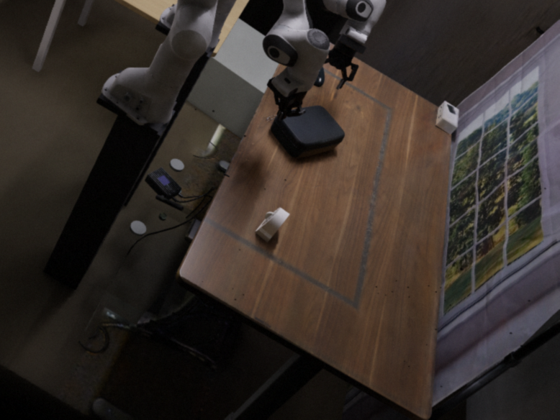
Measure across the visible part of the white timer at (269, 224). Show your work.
Actual size ≈ 9.9 cm
Endpoints: (260, 236), (282, 209)
Apparent size = √((282 - 260)² + (236 - 209)²) = 35 px
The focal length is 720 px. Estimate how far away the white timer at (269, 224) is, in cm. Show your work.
Distance from the camera = focal length · actual size / apparent size = 720 · 9.9 / 35 = 203.7 cm
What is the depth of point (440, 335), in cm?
203.5
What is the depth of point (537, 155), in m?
2.146
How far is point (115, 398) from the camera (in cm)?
247.2
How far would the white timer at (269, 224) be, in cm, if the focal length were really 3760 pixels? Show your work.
Distance from the camera = focal length · actual size / apparent size = 3760 · 9.9 / 35 = 1063.5 cm
